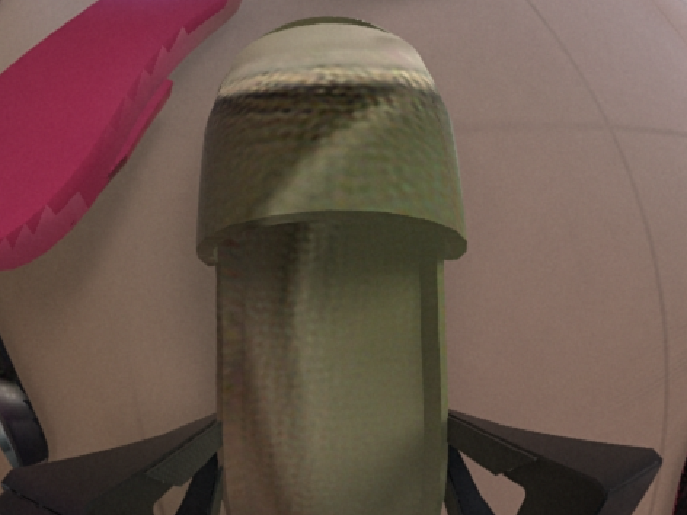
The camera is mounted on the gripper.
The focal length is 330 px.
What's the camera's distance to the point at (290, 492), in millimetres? around 89 millimetres
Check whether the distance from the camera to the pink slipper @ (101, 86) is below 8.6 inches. yep
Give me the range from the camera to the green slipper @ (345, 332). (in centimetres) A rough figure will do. around 10 centimetres
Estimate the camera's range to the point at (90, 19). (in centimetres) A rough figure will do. around 10 centimetres
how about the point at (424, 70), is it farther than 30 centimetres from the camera nope
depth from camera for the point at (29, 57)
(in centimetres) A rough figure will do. around 8 centimetres
